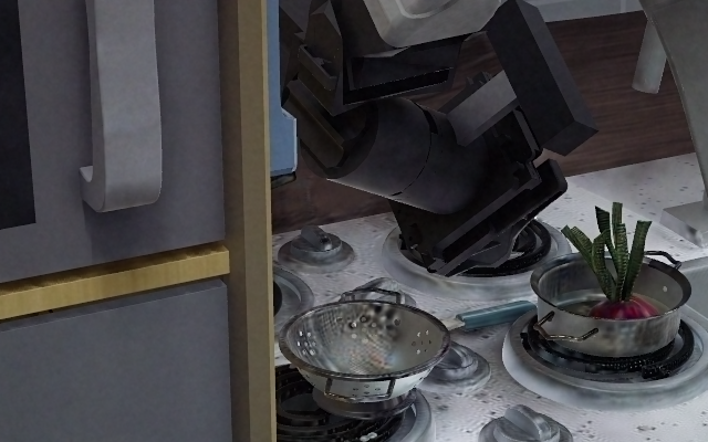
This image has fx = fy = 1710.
Query: What's the depth of the stove knob at [314, 242] in this frame, in mm? Format: JSON
Result: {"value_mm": 1205}
Query: distance camera the metal colander at [354, 362]
Give it in mm. Format: JSON
Result: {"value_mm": 1012}
Query: How far is the stove knob at [314, 242] to point [378, 170], in mm? Format: JSON
Result: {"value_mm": 279}
Query: Tell me how far into the scene point [378, 170] sits, measured from the camera. Give it in mm. Format: JSON
Result: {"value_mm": 933}
Query: How far apart, point to point, are the metal colander at [354, 362] and point [505, 32], in mm? Format: JSON
Result: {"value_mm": 214}
Query: Work out whether point [454, 378] or point [59, 357] is the more distant one. Format: JSON
Result: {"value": "point [454, 378]"}
Query: Which of these two is further from the camera: point [388, 387], point [179, 202]? Format: JSON
Result: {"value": "point [388, 387]"}
Query: Tell me: point [114, 167] or point [505, 32], which is nearer the camera? Format: JSON
Result: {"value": "point [114, 167]"}
